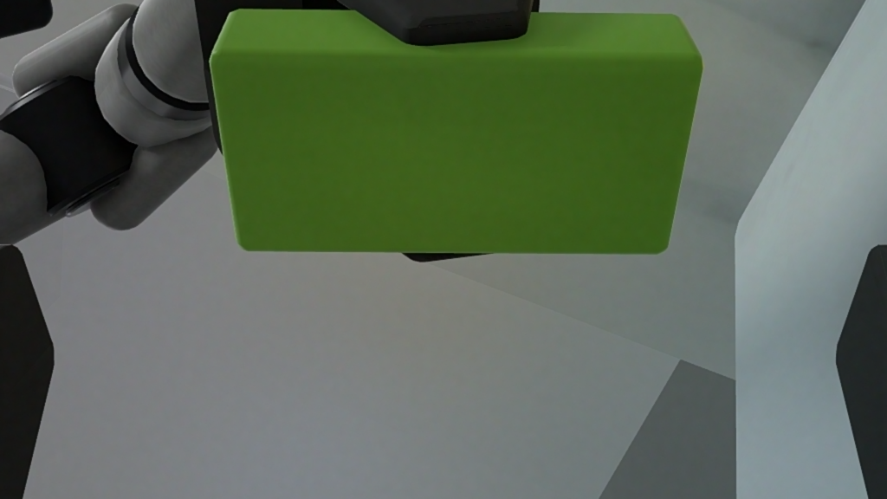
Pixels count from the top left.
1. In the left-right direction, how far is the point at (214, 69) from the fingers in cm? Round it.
3 cm left
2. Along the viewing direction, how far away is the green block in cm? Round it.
~12 cm
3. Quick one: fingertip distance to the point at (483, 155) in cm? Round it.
~3 cm
